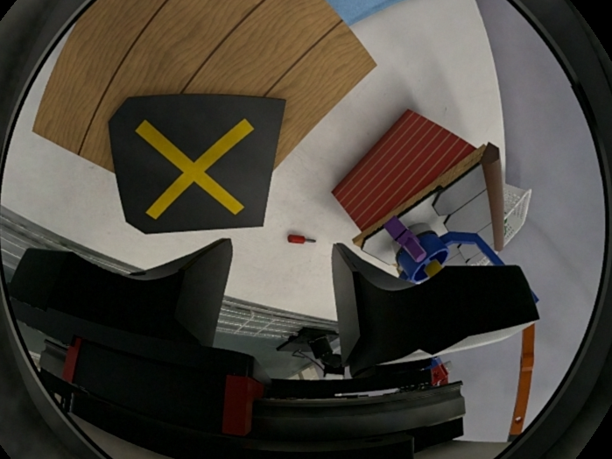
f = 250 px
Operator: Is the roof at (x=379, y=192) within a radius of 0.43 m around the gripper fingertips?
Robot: yep
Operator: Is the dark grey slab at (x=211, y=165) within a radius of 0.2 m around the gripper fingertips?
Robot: yep
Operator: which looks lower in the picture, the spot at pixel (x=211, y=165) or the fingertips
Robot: the fingertips
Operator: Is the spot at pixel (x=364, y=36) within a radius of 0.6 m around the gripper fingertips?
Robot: yep
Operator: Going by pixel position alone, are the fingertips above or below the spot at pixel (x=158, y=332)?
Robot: above
